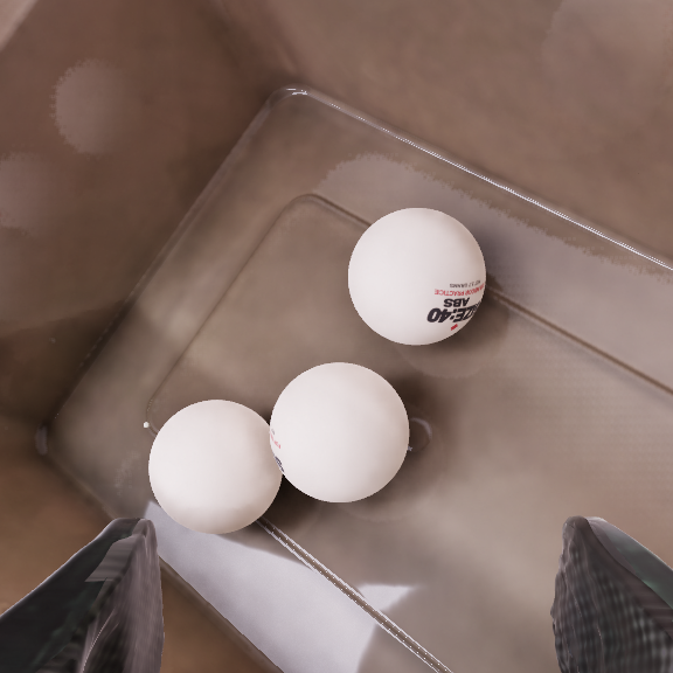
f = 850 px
What's the camera's distance to the white table tennis ball located at (362, 437), in millimeters? Digits only. Answer: 225
Give the depth of the point at (373, 84) relative to the camera. (Unit: millimeters) Digits only. Answer: 280
Judging from the image, how far is the point at (373, 84) from the white table tennis ball located at (362, 437), in millimeters? Digits only. Answer: 122
